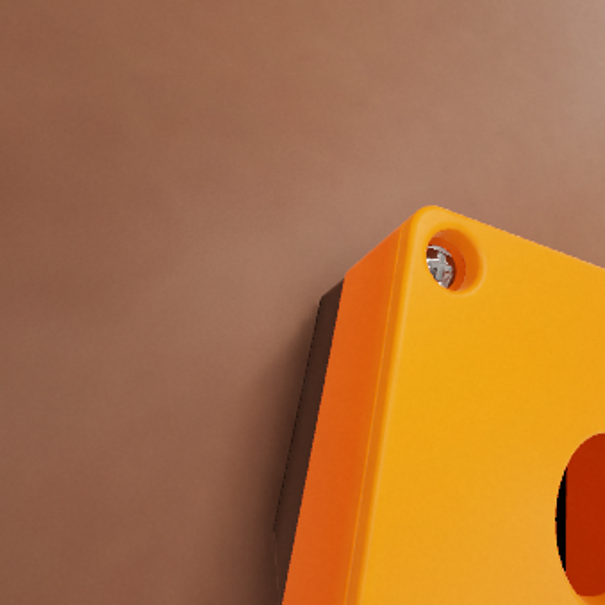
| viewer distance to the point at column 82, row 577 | 3.3 in |
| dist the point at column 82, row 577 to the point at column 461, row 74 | 8.6 in |
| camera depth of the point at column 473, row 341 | 1.3 in |
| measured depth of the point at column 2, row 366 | 3.5 in |
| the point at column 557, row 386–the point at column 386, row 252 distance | 1.2 in |
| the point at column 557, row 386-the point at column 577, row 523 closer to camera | the point at column 557, row 386 |
